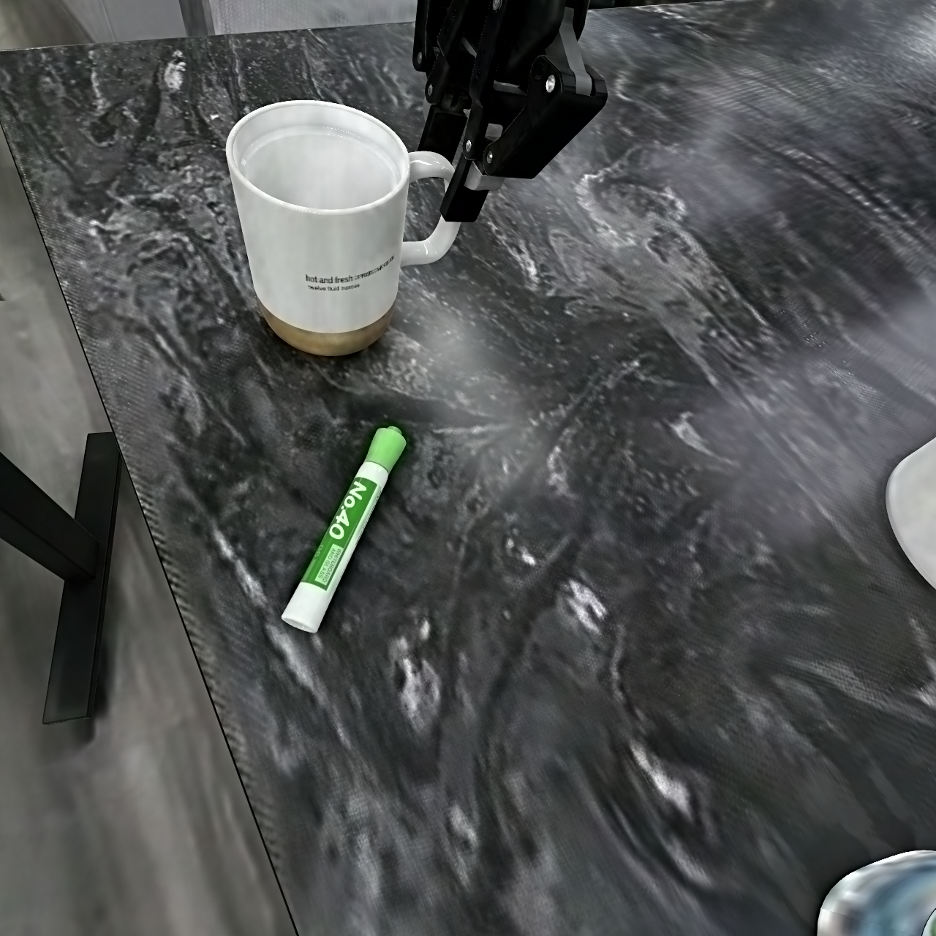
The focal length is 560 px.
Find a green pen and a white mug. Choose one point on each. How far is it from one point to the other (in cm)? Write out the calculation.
Green pen: pixel (337, 535), depth ≈ 28.4 cm
White mug: pixel (314, 289), depth ≈ 29.4 cm
Gap in the image plane ≈ 12.9 cm
Depth gap = 29.4 − 28.4 = 1.0 cm
Total distance = √(gap in the image plane² + depth gap²) = √(12.9² + 1.0²) = 12.9 cm
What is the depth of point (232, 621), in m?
0.27
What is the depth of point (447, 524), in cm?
31.7
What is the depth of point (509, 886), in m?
0.24
